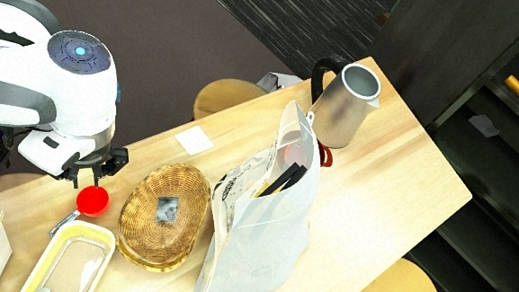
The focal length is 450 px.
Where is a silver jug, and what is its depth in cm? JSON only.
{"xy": [352, 80], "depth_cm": 117.2}
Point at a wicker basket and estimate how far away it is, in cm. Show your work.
Pixel: (187, 241)
Endpoints: (140, 259), (187, 164)
Apparent size = sqrt((187 - 140)^2 + (259 - 164)^2) = 106 px
True size ≈ 22.6 cm
Depth = focal length * true size / apparent size = 450 * 22.6 / 106 = 95.9 cm
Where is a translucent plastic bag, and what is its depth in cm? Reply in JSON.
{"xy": [264, 244], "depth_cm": 77.5}
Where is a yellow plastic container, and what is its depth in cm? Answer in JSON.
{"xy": [67, 256], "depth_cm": 90.6}
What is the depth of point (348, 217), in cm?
121.3
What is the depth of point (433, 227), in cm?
130.8
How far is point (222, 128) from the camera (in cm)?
120.8
